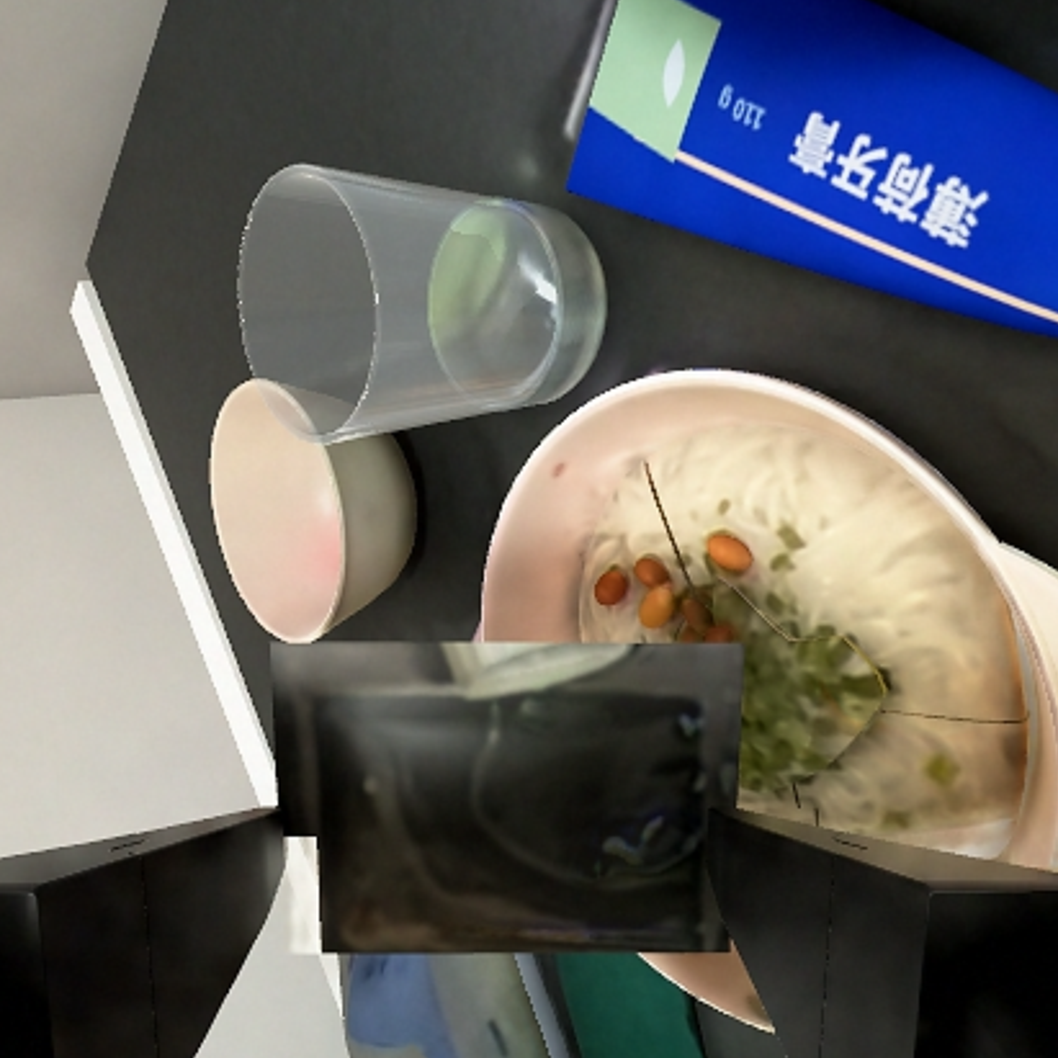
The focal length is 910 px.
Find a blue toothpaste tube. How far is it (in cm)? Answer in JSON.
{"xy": [848, 117], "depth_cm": 20.0}
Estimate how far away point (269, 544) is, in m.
0.410
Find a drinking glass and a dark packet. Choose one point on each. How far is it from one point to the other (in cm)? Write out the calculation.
Drinking glass: pixel (351, 256), depth ≈ 28.8 cm
Dark packet: pixel (436, 822), depth ≈ 15.9 cm
Offset across the image ≈ 14.5 cm
Depth offset = 28.8 - 15.9 = 12.9 cm
Straight-line distance = √(offset across the image² + depth offset²) = √(14.5² + 12.9²) = 19.4 cm
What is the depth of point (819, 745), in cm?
21.1
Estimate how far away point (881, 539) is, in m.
0.200
